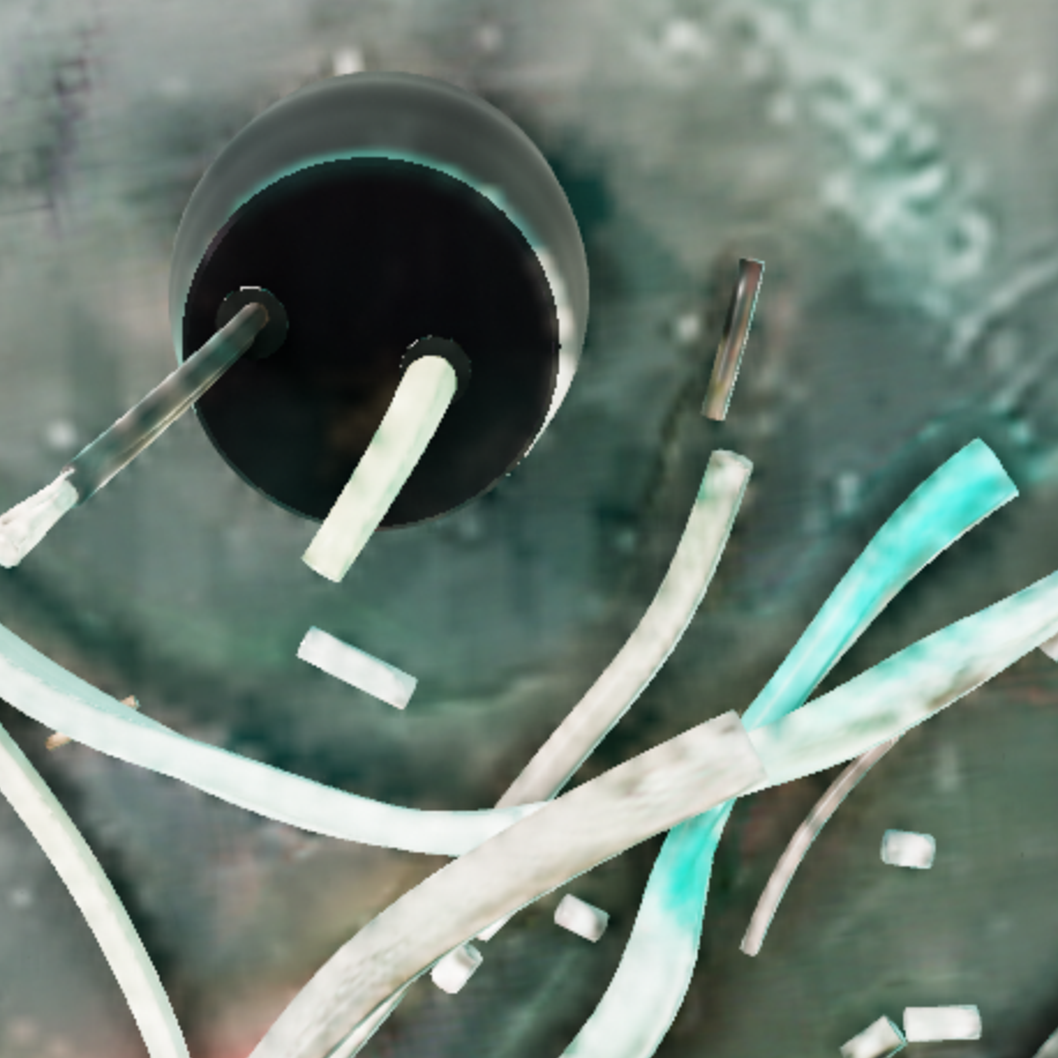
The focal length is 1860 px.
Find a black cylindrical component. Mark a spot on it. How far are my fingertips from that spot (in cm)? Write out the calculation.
Where the fingertips would meet: pixel (358, 766), depth ≈ 9.4 cm
Black cylindrical component: pixel (366, 215), depth ≈ 15.1 cm
Forward = object depth − fingertip depth = 15.1 − 9.4 = 5.7 cm
Right of the fingertips ≈ -0.2 cm
Down from the fingertips ≈ -3.9 cm
Total distance = √(forward² + right² + down²) = √(5.7² + (-0.2)² + (-3.9)²) = 6.9 cm
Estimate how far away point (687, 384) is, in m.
0.20
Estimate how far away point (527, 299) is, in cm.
15.3
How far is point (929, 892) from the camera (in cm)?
22.1
